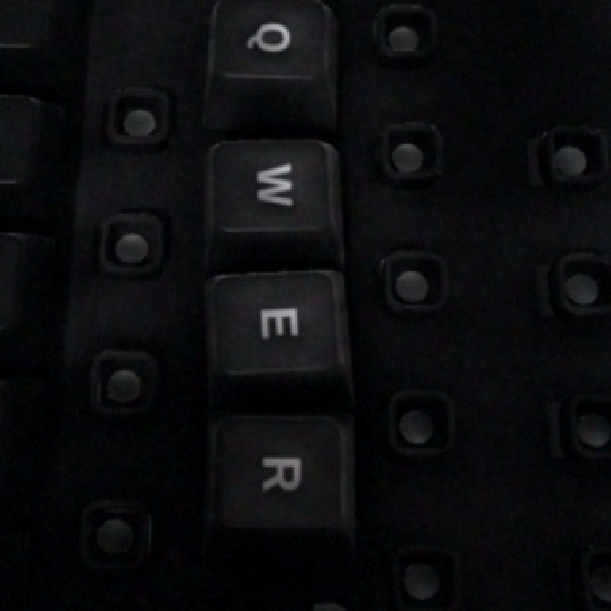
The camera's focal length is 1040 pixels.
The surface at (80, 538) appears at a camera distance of 12.6 centimeters.
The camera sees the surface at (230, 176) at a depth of 13.1 centimeters.
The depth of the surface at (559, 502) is 13.3 centimeters.
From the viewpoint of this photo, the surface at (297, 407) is 12.9 centimeters away.
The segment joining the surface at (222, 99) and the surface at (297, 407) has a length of 4.2 centimeters.
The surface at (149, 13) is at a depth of 15.3 centimeters.
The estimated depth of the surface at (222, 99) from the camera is 13.8 centimeters.
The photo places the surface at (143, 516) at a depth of 12.7 centimeters.
